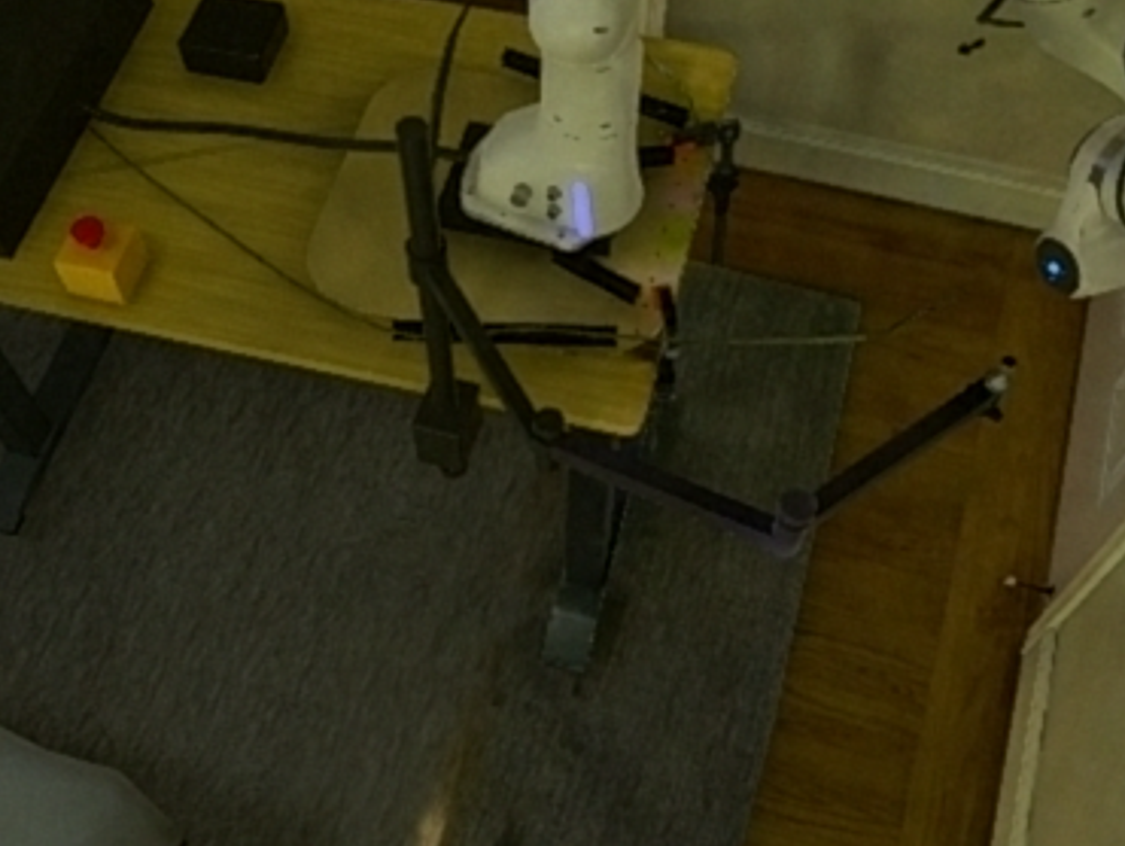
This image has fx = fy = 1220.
**0.047m: is the emergency stop switch seen at x=86, y=254 wider than that?**
yes

**What's the distance from my viewpoint to the small black box seen at x=220, y=19? I need it in m. Round it.**
1.7m

**What's the as-the-crow-flies distance from the small black box seen at x=220, y=19 to the emergency stop switch seen at x=86, y=254? I need it in m. Round it.**
0.4m

